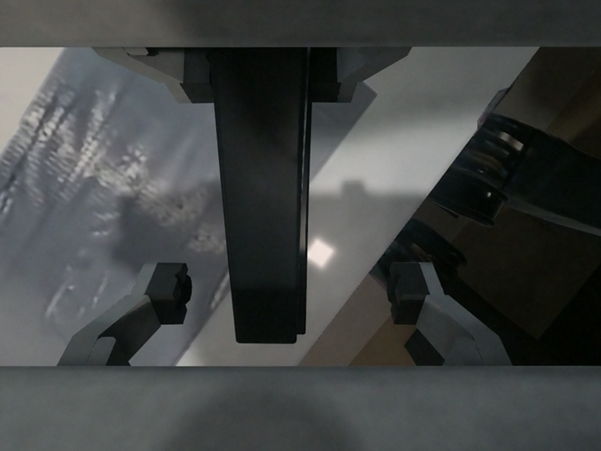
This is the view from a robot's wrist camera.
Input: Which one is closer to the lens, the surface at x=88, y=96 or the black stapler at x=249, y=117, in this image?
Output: the black stapler at x=249, y=117
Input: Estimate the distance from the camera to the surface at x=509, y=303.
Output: approximately 104 centimetres
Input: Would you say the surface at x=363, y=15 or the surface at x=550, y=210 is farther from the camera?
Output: the surface at x=550, y=210
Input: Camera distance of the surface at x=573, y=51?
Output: approximately 95 centimetres
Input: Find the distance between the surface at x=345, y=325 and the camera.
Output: approximately 105 centimetres
